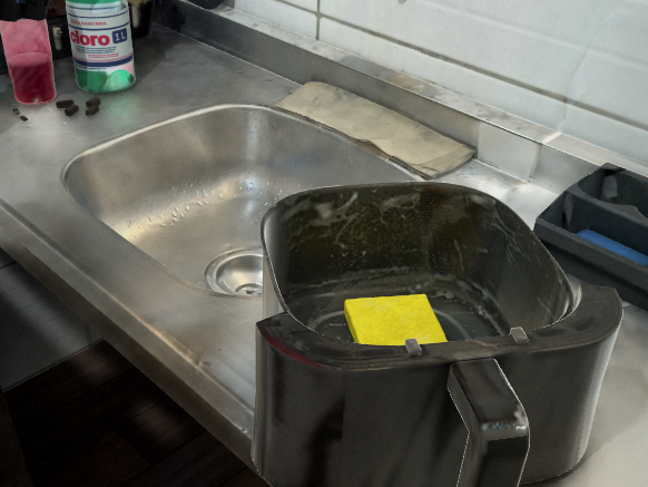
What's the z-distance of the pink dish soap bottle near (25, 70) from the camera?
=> It's about 110.8 cm away.
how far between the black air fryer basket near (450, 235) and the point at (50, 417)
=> About 142.1 cm, straight-line.
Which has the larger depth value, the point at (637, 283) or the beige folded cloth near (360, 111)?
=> The beige folded cloth near (360, 111).
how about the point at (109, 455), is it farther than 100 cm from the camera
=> Yes.
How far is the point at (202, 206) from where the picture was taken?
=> 117.0 cm.
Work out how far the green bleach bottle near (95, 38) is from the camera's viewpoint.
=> Somewhere near 113.1 cm.
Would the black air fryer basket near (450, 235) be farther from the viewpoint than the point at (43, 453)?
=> No.
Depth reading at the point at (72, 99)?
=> I'd estimate 116.2 cm.
